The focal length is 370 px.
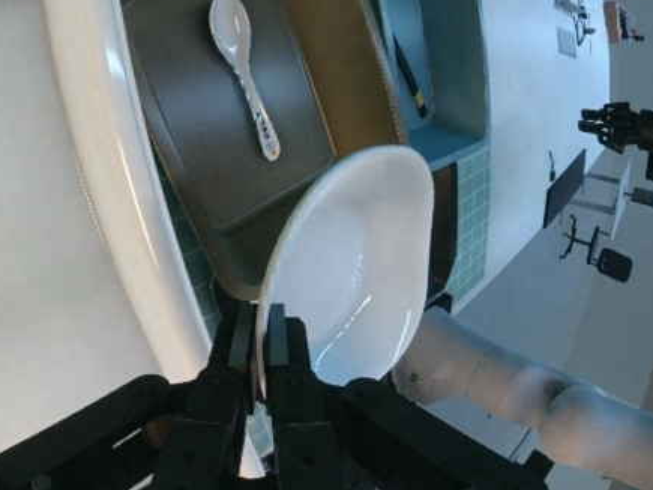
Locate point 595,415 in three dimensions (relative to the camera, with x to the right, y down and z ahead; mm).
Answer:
(354, 224, 369)

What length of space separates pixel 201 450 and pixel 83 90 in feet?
0.642

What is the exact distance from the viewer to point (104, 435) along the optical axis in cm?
6.7

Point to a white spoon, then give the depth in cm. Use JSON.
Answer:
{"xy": [230, 27], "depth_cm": 29.6}

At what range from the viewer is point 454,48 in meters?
0.469

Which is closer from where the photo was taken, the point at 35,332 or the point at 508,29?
the point at 35,332

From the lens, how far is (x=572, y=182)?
128.2cm

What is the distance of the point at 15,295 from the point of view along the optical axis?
24.2 cm

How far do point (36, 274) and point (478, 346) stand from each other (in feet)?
2.036

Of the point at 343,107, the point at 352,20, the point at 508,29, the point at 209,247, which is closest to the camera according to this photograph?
the point at 209,247

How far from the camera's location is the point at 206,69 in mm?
298

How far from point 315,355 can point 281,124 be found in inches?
9.95

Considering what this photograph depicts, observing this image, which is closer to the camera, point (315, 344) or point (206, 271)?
point (315, 344)

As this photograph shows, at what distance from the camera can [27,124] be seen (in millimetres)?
215

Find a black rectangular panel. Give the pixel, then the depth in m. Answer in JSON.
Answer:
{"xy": [554, 205], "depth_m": 1.135}

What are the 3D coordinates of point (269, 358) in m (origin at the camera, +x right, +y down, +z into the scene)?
(-0.016, 0.033, 0.103)

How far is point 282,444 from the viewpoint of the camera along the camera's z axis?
6.9 centimetres

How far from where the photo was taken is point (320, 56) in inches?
13.59

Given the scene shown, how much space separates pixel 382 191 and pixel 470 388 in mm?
512
